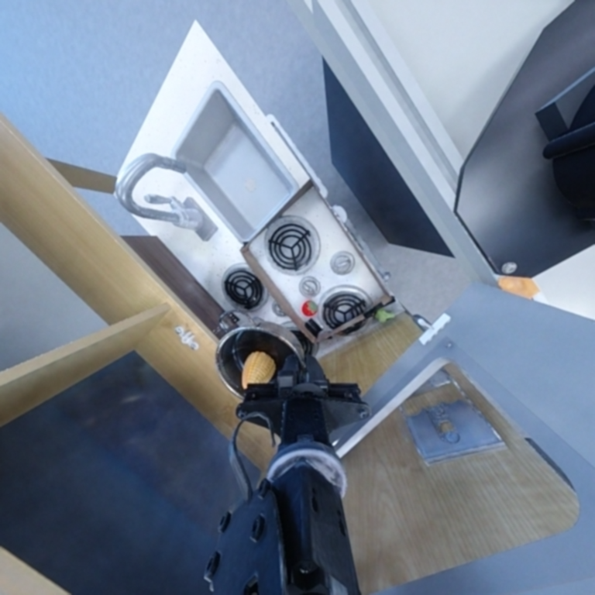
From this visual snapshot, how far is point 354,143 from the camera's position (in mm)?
468

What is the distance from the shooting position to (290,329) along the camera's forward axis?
48.3 centimetres

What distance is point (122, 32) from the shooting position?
83.4 cm

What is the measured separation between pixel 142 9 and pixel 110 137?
1.862 ft

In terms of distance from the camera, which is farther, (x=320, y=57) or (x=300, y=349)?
(x=320, y=57)

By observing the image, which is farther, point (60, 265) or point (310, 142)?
point (310, 142)

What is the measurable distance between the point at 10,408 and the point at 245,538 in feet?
0.790

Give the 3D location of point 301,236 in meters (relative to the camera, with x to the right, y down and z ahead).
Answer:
(0.009, -0.135, 0.395)

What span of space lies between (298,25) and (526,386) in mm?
1313

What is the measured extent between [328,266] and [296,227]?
0.112m

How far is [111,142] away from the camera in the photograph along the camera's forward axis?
100.9cm

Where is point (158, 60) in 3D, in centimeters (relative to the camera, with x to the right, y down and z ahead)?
(-66.0, -112.3, 84.5)

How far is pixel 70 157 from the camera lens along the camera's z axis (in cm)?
108.4

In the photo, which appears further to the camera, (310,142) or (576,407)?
(310,142)

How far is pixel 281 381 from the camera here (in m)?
0.148

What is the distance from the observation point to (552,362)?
90 millimetres

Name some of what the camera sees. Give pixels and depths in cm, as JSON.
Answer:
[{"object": "tap spout", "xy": [145, 161], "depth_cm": 25.5}, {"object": "yellow corn", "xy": [258, 362], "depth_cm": 19.4}]

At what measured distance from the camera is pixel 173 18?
0.784 meters
